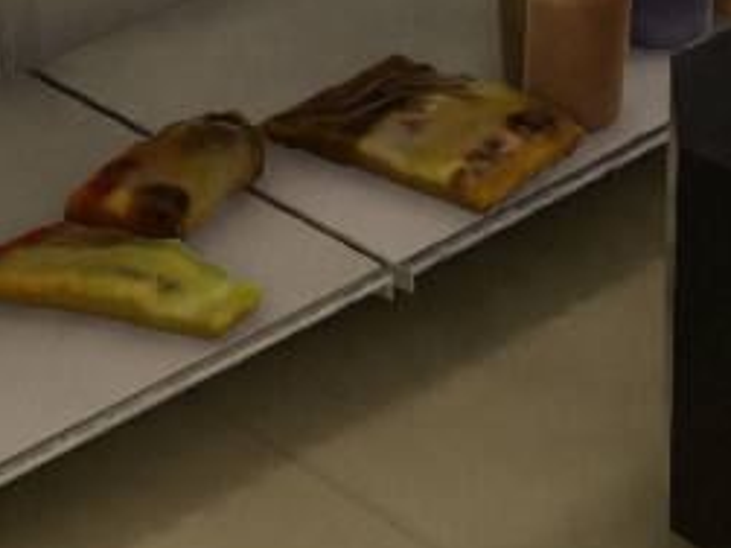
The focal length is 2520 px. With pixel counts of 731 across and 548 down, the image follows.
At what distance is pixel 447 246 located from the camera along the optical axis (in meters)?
1.351

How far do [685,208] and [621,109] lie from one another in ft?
1.162

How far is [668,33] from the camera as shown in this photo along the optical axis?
1.516 meters

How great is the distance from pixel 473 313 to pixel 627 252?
112 mm

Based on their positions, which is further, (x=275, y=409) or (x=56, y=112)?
(x=56, y=112)

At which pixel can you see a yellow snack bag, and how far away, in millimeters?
[479, 135], 1395 millimeters

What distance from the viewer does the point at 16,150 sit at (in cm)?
145.6

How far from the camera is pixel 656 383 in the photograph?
1383 millimetres

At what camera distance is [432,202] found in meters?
1.383

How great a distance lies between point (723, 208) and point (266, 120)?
1.401 feet

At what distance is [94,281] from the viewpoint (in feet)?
4.218

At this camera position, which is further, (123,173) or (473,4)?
(473,4)

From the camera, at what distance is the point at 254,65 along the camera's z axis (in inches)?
60.44

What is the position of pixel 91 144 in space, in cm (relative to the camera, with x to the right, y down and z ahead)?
(-15.9, -7.5, 145.8)

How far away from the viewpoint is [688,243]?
3.637ft

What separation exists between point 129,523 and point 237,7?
433mm

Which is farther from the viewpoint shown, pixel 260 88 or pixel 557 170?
pixel 260 88

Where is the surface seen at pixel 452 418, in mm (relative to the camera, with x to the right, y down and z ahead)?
(47, 78, 1363)

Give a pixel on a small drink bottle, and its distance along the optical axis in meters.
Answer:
(583, 30), 1.397 meters
